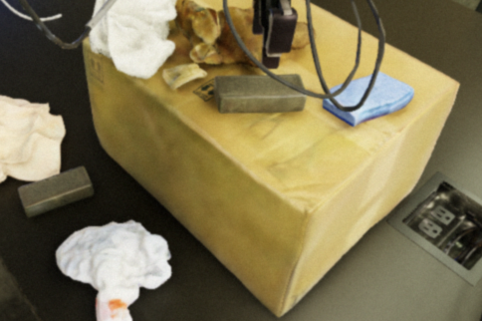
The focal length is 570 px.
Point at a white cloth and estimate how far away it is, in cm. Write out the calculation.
Position in the image: (127, 268)
Opposite edges: (94, 289), (167, 242)
Size in the image = √((167 - 94)² + (289 - 242)²) = 87 px
Physical size ≈ 12.9 cm
Depth = focal length × physical size / size in the image = 570 × 12.9 / 87 = 84.5 cm
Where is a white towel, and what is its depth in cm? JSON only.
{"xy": [132, 51], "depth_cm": 82.0}
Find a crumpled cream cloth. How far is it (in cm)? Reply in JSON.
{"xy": [18, 145], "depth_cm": 104.8}
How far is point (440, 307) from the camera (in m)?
0.855
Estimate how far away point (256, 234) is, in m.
0.783
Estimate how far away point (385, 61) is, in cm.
86.3
